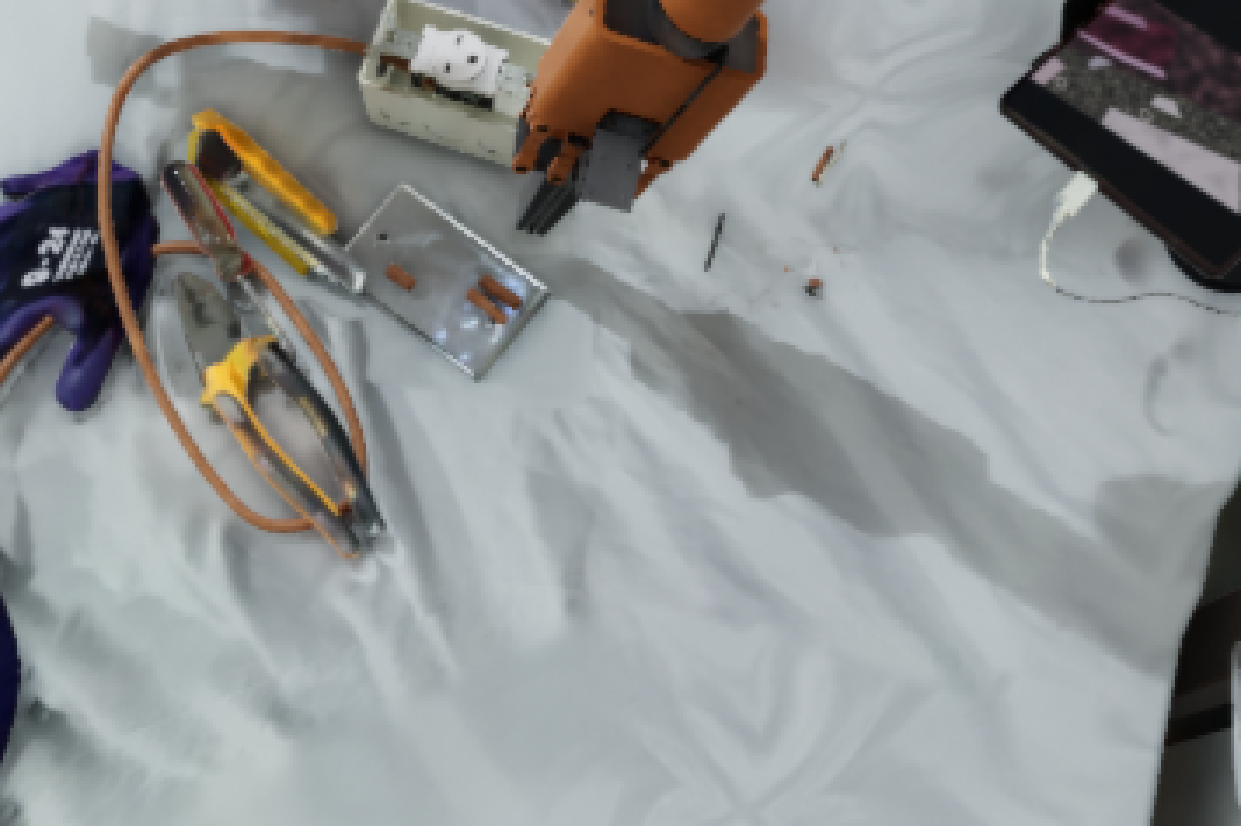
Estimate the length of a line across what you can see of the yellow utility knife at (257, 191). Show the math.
Physical size ≈ 13.7 cm
Opposite edges: (193, 133), (362, 287)
Apparent size = sqrt((362 - 193)^2 + (287 - 133)^2) = 229 px
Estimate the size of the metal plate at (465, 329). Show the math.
Physical size ≈ 11.2 cm
Opposite edges: (364, 226), (515, 338)
Apparent size = sqrt((515 - 364)^2 + (338 - 226)^2) = 188 px
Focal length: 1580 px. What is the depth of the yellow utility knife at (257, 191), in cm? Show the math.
Distance = focal length * physical size / apparent size = 1580 * 13.7 / 229 = 94.5 cm
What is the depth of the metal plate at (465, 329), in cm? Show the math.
Distance = focal length * physical size / apparent size = 1580 * 11.2 / 188 = 94.1 cm
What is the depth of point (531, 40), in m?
0.91
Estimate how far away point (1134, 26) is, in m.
0.86
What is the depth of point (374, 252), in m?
0.92
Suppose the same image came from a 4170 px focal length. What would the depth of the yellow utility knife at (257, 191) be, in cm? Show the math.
Distance = focal length * physical size / apparent size = 4170 * 13.7 / 229 = 249.5 cm
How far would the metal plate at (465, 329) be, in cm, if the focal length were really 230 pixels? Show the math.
Distance = focal length * physical size / apparent size = 230 * 11.2 / 188 = 13.7 cm
